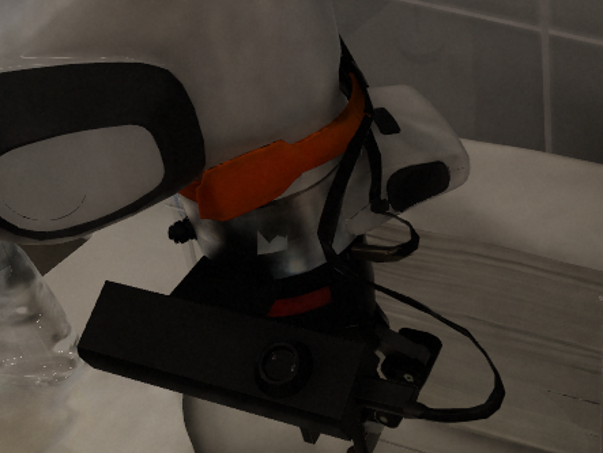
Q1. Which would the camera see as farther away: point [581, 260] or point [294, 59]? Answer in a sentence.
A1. That's point [581, 260].

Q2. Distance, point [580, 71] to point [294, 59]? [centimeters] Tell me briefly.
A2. Around 26cm.

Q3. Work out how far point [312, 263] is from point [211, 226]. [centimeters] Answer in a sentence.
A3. That's roughly 5cm.

